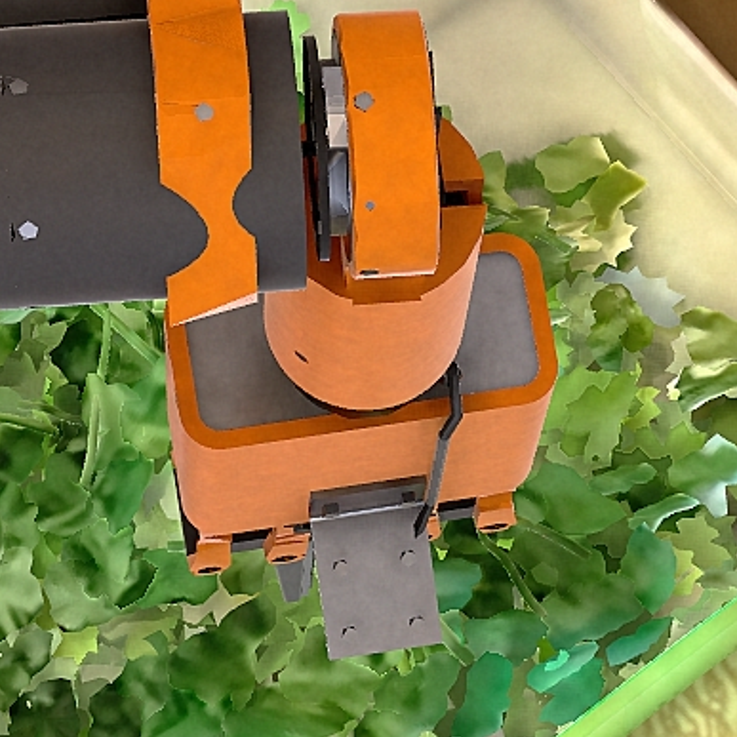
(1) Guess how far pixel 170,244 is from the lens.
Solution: around 81.7 cm
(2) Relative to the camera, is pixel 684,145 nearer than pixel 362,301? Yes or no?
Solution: no
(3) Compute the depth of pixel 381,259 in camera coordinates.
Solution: around 82.8 cm
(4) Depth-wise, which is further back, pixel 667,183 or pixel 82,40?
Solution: pixel 667,183
